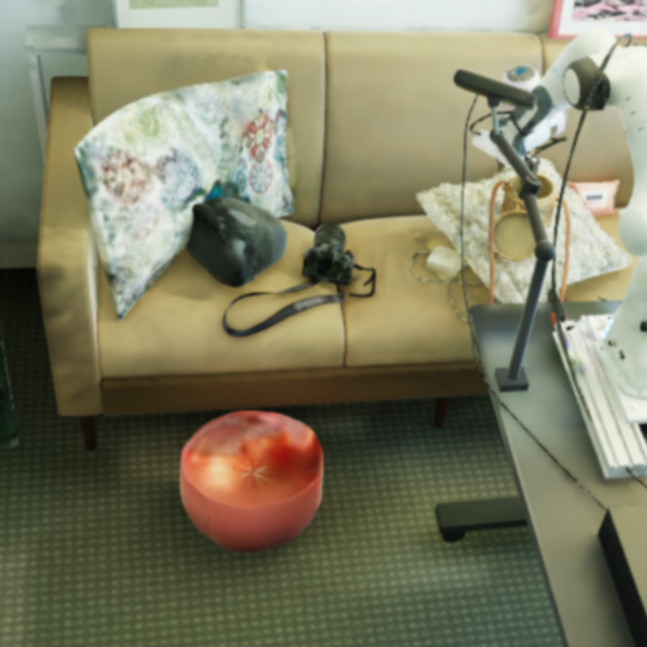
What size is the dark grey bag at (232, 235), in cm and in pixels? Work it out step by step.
Physical size ≈ 22.8 cm
Opposite edges: (200, 202), (265, 268)
Size in the image = √((265 − 200)² + (268 − 202)²) = 93 px
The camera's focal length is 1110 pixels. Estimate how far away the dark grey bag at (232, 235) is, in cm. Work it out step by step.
Depth = focal length × physical size / size in the image = 1110 × 22.8 / 93 = 272.1 cm
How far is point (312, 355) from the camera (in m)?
2.769
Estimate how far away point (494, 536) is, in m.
2.929
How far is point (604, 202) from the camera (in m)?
3.167
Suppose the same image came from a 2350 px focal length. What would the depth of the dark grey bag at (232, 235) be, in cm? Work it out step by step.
Depth = focal length × physical size / size in the image = 2350 × 22.8 / 93 = 576.1 cm
